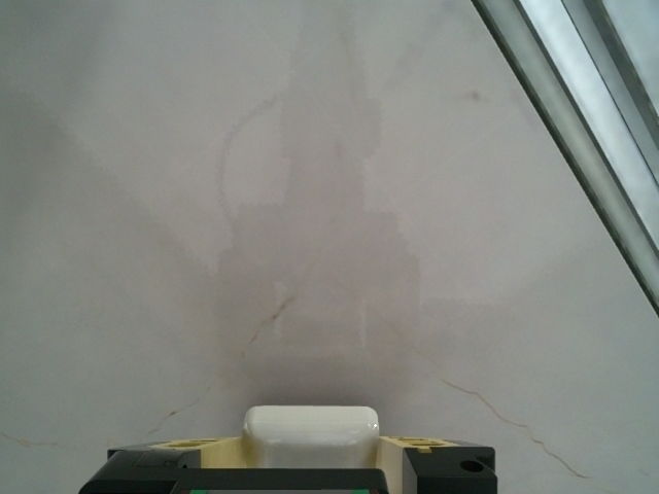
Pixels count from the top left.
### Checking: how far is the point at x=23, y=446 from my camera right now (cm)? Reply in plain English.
Along the camera's viewing axis, the point at x=23, y=446 is 21.4 cm out.

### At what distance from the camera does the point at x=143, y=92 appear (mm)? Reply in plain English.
The point at x=143, y=92 appears at a camera distance of 148 mm.

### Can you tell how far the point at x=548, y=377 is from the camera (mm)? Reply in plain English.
From where the picture was taken, the point at x=548, y=377 is about 193 mm away.

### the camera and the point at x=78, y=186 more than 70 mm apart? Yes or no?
yes

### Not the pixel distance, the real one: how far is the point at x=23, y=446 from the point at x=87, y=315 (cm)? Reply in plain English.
The point at x=87, y=315 lies at a distance from the point at x=23, y=446 of about 8.8 cm.

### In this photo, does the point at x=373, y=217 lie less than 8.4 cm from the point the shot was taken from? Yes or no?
no

